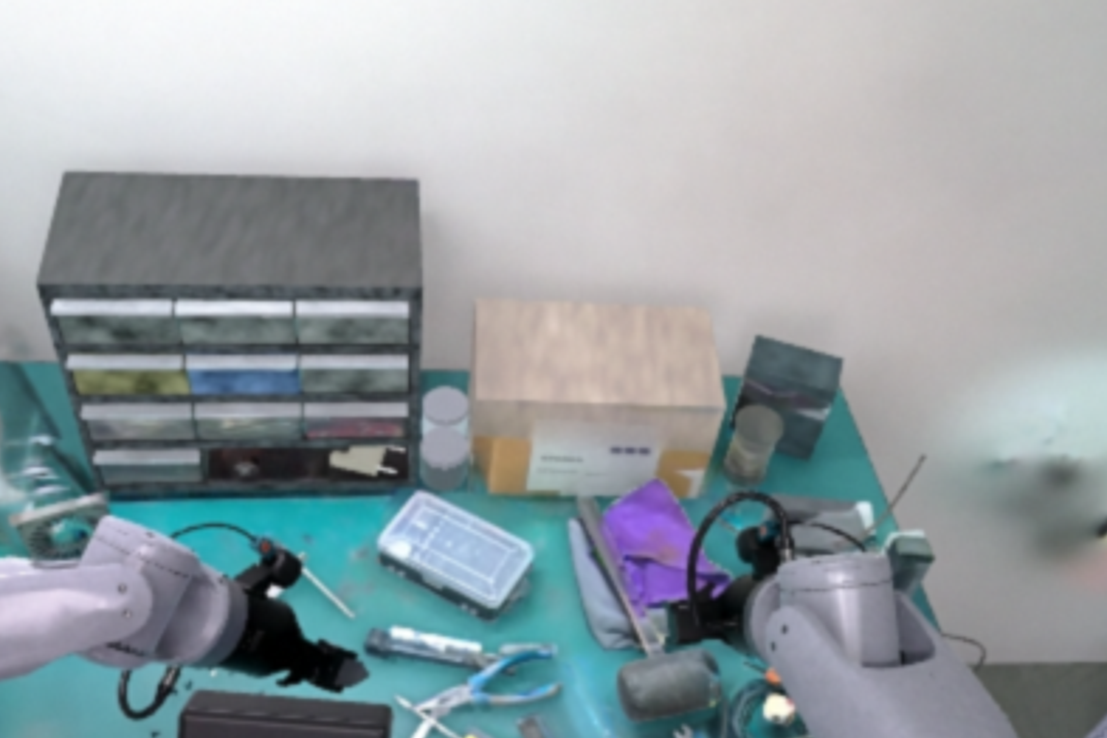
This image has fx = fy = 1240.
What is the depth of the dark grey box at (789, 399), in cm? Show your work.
Physical size ~ 11.1 cm
Edge pixels: (740, 385), (828, 411)
Size in pixels = sqrt((828 - 740)**2 + (411 - 385)**2) = 92 px
Distance from the camera = focal length * physical size / size in pixels = 1240 * 11.1 / 92 = 149.6 cm
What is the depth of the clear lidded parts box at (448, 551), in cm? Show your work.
Physical size ~ 17.2 cm
Edge pixels: (392, 521), (527, 594)
Size in pixels = sqrt((527 - 392)**2 + (594 - 521)**2) = 153 px
Distance from the camera = focal length * physical size / size in pixels = 1240 * 17.2 / 153 = 139.4 cm
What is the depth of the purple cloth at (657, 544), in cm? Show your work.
Physical size ~ 14.2 cm
Edge pixels: (633, 490), (681, 596)
Size in pixels = sqrt((681 - 633)**2 + (596 - 490)**2) = 116 px
Distance from the camera = focal length * physical size / size in pixels = 1240 * 14.2 / 116 = 151.8 cm
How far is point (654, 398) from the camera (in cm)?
139.0
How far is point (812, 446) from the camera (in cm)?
156.2
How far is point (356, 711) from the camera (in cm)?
66.3
